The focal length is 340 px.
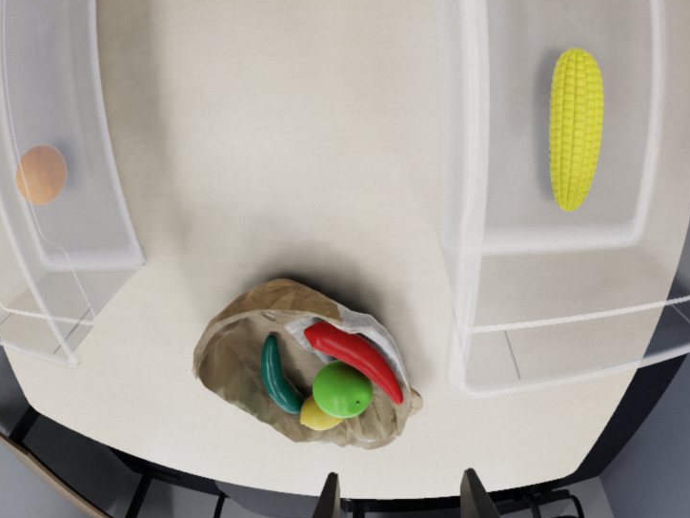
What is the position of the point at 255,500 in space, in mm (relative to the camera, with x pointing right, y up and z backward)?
(-378, -964, -1085)

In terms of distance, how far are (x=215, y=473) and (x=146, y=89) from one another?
0.51 meters

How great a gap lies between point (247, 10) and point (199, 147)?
8.7 cm

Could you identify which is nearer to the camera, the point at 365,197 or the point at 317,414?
the point at 365,197

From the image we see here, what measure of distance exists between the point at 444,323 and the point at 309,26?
0.21 metres

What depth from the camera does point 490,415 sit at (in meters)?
0.29

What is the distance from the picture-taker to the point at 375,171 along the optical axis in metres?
0.19

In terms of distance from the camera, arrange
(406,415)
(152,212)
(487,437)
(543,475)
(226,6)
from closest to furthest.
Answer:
(226,6) < (152,212) < (406,415) < (487,437) < (543,475)

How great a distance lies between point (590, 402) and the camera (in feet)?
0.91

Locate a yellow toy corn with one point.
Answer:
(574, 95)

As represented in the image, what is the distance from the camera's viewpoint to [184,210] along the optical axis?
21.0 cm

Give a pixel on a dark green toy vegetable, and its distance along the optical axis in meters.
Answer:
[289,403], 0.257 meters

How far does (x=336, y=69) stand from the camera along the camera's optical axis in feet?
0.52

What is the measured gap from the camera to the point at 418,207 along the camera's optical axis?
0.19m

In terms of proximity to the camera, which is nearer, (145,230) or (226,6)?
(226,6)

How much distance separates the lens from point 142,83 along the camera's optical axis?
16.9 cm

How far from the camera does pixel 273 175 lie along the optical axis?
0.632 feet

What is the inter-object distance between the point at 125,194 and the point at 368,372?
0.22 m

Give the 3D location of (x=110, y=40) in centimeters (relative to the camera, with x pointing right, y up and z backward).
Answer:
(-16.2, 14.2, -15.4)

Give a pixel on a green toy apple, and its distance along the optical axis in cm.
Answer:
(336, 388), 22.1 cm

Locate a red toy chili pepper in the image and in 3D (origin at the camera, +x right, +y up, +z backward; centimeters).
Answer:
(364, 353), at (1.3, -6.4, -22.3)
